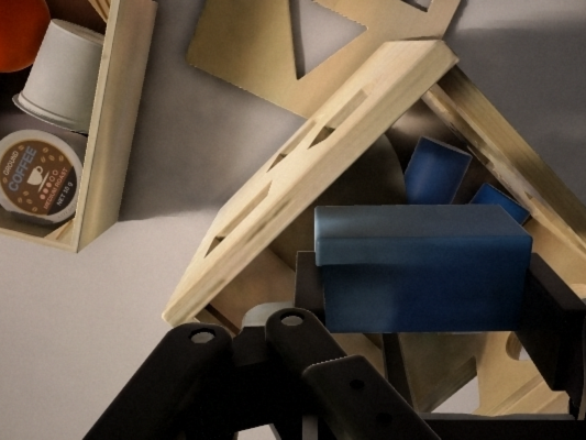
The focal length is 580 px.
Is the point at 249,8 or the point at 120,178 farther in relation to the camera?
the point at 120,178

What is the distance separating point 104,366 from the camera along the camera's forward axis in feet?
1.260

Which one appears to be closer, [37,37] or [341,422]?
[341,422]

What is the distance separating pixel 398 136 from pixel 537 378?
14.5 centimetres

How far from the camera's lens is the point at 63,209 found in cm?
30.5

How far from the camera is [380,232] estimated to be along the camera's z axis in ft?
0.506

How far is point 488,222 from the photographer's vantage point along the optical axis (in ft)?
0.524

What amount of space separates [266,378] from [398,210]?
7.4 centimetres

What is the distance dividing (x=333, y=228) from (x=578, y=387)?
2.78 inches

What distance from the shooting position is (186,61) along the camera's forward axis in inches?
12.79

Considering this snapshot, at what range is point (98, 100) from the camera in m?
0.276

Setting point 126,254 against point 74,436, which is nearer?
point 126,254

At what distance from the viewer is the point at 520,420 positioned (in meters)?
0.096

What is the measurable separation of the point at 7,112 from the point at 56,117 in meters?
0.070

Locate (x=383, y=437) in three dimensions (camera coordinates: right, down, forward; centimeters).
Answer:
(1.3, 3.1, 8.2)

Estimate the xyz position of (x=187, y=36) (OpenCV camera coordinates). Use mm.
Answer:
(-59, -103, 326)

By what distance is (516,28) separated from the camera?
1.040 feet
